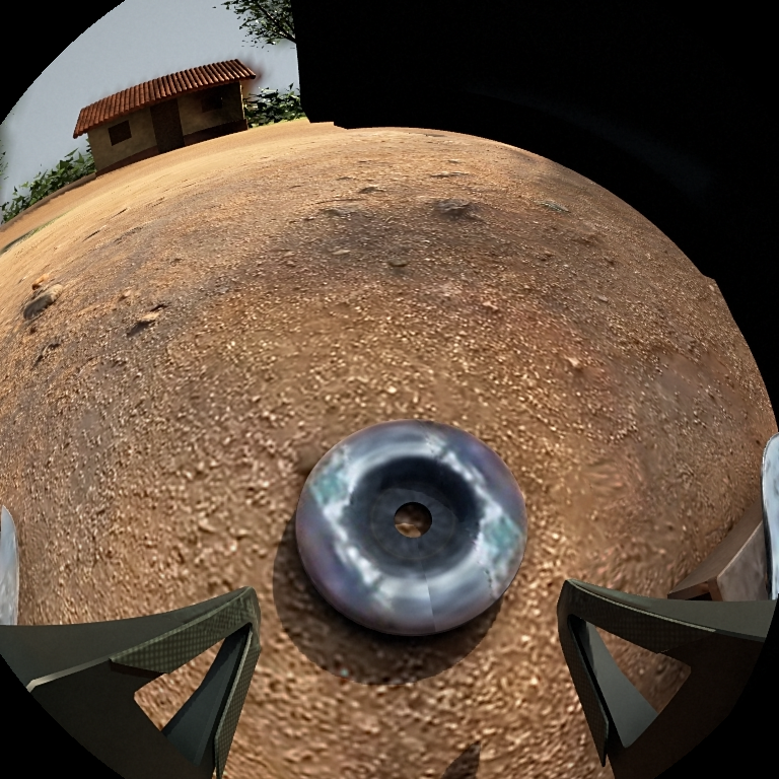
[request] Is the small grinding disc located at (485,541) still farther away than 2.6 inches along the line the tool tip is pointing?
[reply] no
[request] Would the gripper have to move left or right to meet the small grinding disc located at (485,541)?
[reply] right
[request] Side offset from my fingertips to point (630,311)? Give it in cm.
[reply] 21.9 centimeters to the right
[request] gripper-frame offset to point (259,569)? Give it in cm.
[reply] 6.1 centimeters to the left, then 1.0 centimeters down, then 3.3 centimeters forward
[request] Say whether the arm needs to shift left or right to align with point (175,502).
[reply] left
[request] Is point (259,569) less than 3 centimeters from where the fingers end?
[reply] no
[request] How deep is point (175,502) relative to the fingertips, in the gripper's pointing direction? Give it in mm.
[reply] approximately 51 millimeters
